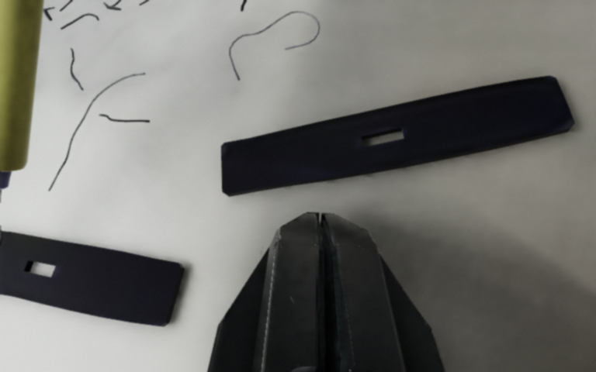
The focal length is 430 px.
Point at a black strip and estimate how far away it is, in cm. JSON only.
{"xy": [84, 290], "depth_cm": 12.5}
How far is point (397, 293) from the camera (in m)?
0.075
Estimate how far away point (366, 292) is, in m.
0.066
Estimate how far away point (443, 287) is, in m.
0.105
